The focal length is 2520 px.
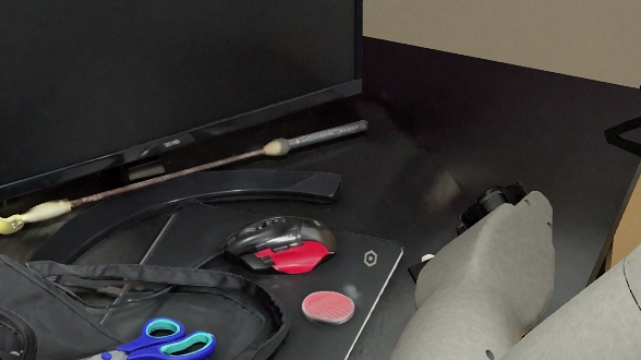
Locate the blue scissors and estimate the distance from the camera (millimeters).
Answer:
(147, 345), 2540 millimeters

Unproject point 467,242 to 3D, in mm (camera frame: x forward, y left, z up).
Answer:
(2237, -130, -56)

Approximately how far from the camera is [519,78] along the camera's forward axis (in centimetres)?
300.8

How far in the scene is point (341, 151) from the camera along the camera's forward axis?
2877 mm

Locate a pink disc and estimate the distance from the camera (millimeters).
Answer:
(322, 304), 2622 millimeters

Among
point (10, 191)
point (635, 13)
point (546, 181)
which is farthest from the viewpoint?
point (635, 13)

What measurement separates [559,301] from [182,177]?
45.1 centimetres

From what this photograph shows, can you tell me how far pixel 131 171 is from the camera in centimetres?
278.9

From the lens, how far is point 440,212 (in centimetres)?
278.1

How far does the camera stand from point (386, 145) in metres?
2.887

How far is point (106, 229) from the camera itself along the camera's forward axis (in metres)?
2.726

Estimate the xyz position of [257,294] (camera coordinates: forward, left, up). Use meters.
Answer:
(2.615, 0.065, -0.118)

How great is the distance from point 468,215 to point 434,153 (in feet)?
1.780

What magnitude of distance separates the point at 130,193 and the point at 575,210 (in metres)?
0.492

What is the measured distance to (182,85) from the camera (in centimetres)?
267.0

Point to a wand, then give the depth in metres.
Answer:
[278, 145], 2.843 metres

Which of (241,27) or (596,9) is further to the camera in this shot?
(596,9)

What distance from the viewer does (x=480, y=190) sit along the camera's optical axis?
9.239 ft

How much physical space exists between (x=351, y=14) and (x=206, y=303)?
14.19 inches

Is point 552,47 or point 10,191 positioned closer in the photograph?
point 10,191
